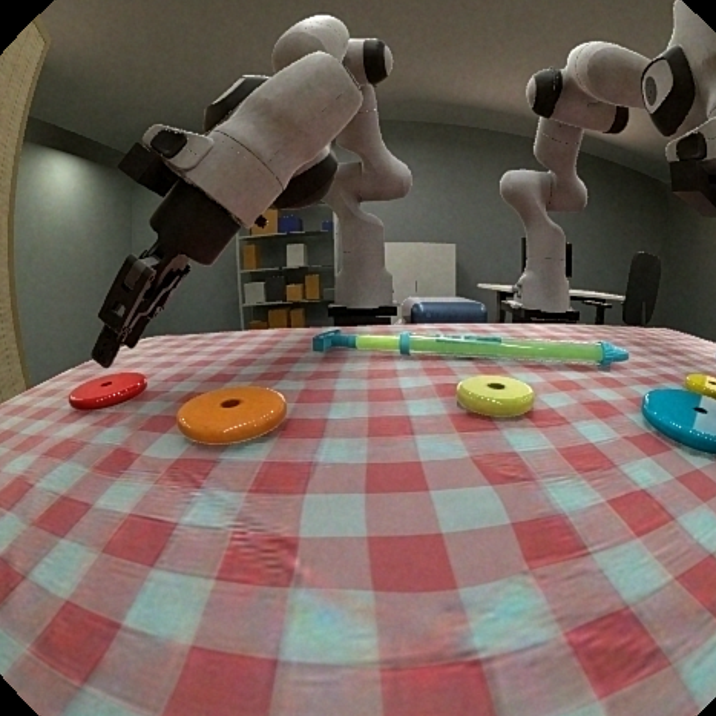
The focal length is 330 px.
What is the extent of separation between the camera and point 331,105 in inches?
8.64

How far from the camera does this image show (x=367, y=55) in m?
0.433

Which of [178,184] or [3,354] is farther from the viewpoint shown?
[3,354]

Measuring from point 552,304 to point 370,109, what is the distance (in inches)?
25.54

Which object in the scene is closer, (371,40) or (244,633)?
(244,633)

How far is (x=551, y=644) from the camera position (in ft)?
0.207

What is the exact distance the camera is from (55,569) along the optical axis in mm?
81

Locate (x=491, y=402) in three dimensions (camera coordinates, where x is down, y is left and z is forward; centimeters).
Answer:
(3.2, -9.8, 22.8)

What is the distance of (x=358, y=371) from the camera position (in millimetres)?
360

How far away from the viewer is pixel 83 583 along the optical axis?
8.1cm

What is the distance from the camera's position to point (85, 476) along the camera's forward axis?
15.3 centimetres

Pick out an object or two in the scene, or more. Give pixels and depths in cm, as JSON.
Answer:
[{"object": "yellow green disc", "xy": [486, 396], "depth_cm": 23.4}, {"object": "red disc", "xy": [83, 400], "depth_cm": 24.3}, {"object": "orange disc", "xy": [224, 417], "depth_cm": 21.4}, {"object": "long green toy", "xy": [485, 348], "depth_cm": 37.3}, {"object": "teal disc", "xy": [666, 416], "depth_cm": 16.9}]

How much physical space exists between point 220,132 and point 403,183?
2.024ft

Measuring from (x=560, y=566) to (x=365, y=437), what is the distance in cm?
14.5

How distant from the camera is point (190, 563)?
0.350 ft

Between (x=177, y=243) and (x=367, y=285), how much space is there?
1.963ft

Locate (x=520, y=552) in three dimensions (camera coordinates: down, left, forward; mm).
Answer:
(80, -66, 108)
